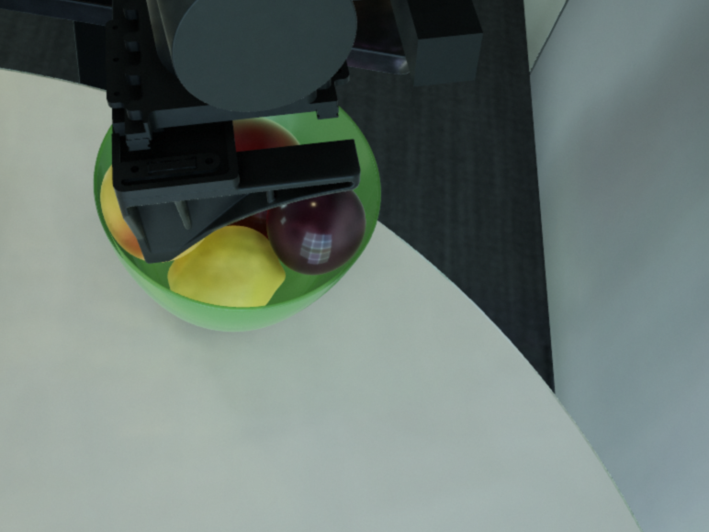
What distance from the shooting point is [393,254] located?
1.930 ft

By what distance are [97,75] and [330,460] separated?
737mm

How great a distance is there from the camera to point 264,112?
381mm

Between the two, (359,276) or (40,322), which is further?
(359,276)

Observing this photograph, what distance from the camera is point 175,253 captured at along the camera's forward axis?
1.459 feet

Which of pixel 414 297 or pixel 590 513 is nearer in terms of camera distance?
pixel 590 513

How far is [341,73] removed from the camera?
39.1cm

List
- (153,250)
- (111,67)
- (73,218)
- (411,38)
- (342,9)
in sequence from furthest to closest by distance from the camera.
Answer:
(73,218) → (153,250) → (111,67) → (411,38) → (342,9)

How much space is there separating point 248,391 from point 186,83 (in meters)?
0.28

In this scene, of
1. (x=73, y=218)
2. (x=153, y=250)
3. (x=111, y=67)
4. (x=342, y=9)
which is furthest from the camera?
(x=73, y=218)

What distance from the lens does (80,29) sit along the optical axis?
103.8 centimetres

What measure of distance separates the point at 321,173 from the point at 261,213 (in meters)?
0.13

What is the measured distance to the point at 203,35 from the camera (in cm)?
26.8

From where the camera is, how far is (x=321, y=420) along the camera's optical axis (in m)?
0.53

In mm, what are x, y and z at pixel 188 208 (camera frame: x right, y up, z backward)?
(-74, 26, -414)

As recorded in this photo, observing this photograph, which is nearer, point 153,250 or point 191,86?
point 191,86

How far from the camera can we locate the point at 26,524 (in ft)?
1.54

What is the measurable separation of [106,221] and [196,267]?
0.05 metres

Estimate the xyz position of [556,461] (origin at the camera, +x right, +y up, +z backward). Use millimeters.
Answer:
(116, -112, -540)

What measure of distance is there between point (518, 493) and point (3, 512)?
0.27 m

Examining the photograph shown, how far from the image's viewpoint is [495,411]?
1.800 feet

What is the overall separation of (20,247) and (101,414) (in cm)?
11.5

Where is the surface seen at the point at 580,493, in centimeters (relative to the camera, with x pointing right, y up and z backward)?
(12.8, -12.9, -53.3)
